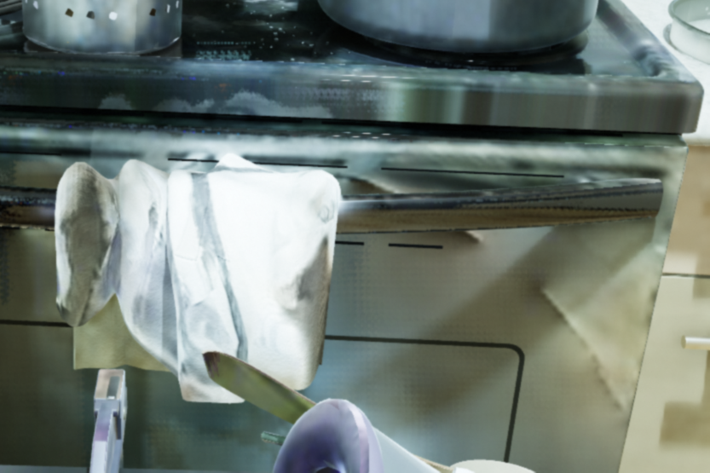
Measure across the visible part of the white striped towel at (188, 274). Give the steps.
Actual size ≈ 17.9 cm
Edges: (56, 260), (329, 290)
Apparent size = √((329 − 56)² + (290 − 260)²) = 275 px
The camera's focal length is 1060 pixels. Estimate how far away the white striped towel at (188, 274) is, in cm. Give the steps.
Depth = focal length × actual size ÷ apparent size = 1060 × 17.9 ÷ 275 = 69.0 cm
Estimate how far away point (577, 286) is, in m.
0.795
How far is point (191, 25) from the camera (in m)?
0.850
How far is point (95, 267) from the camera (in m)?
0.701
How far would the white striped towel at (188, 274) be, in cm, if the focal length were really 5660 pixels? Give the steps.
Depth = focal length × actual size ÷ apparent size = 5660 × 17.9 ÷ 275 = 368.4 cm
